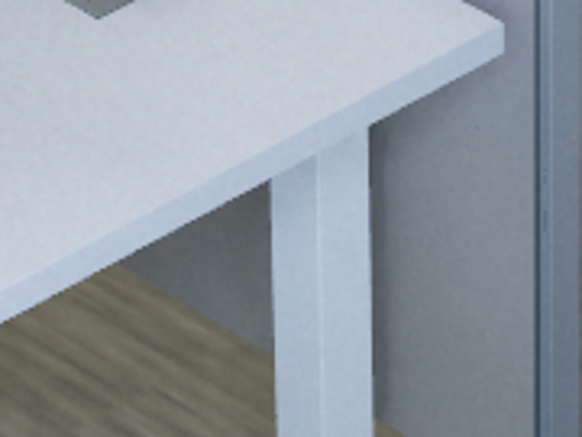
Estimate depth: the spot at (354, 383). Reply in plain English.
Its depth is about 15.0 ft.
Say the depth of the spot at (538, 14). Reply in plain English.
It's about 14.3 ft away.
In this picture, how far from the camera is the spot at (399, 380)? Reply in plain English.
That's 15.2 ft.
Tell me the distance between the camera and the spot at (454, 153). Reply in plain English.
14.7 ft.
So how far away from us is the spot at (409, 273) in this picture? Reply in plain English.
Around 15.0 ft.
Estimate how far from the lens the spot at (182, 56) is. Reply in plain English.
That's 14.1 ft.
